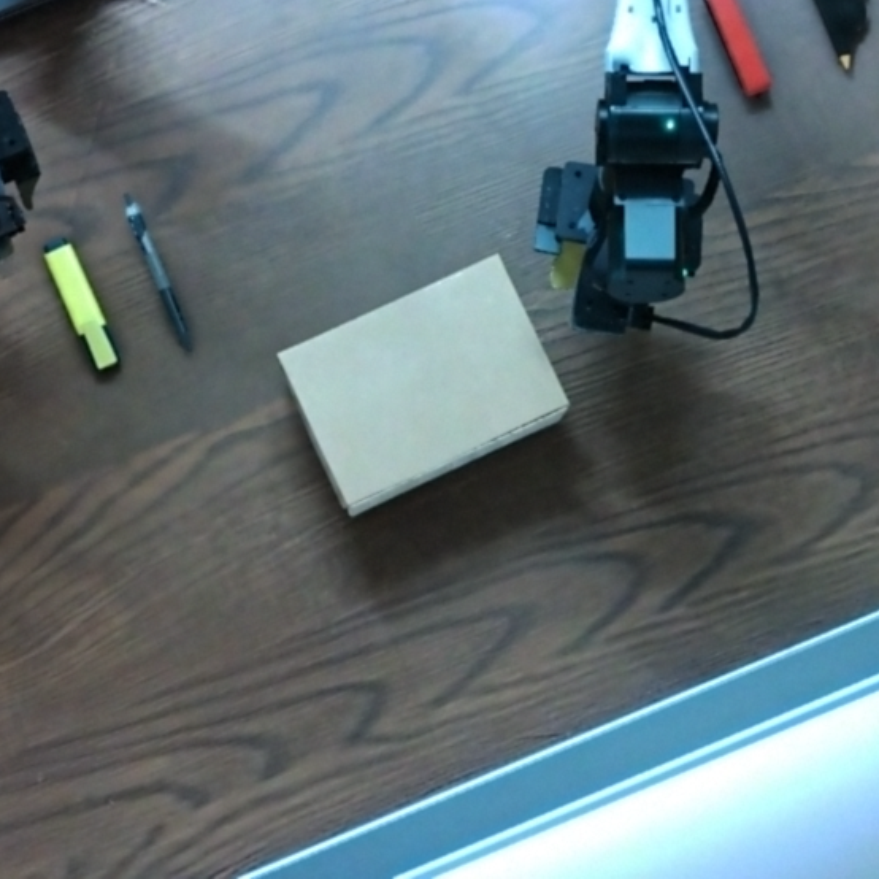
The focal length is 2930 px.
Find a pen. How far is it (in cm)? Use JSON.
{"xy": [184, 337], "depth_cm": 244.6}
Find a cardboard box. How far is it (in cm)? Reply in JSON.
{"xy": [403, 406], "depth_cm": 234.9}
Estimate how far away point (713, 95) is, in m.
2.486
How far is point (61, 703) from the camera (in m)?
2.417
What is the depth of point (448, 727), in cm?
241.6
